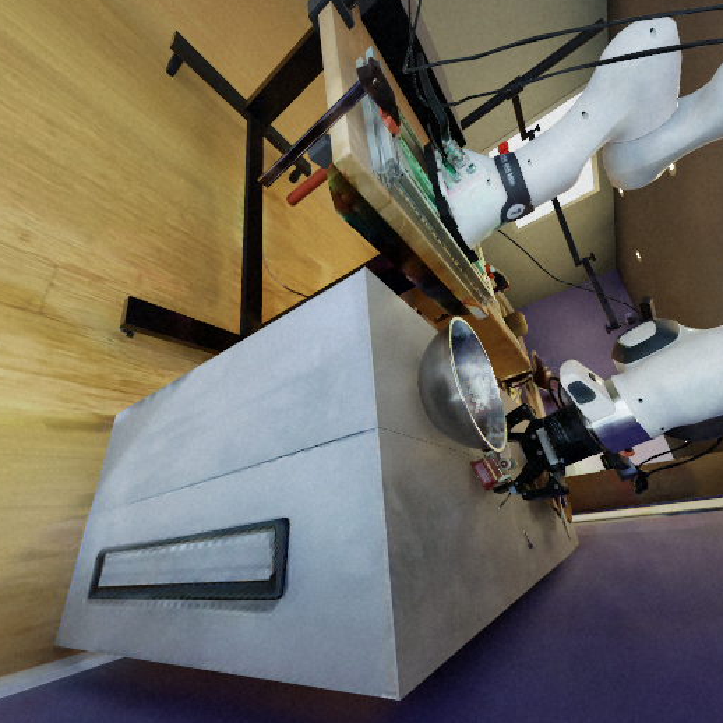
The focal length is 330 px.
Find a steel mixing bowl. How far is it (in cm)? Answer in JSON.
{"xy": [472, 404], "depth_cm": 54.1}
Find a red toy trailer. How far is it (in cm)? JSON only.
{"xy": [486, 469], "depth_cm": 51.9}
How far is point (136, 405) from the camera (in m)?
0.73
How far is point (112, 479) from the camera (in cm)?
67.8
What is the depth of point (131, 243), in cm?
93.2
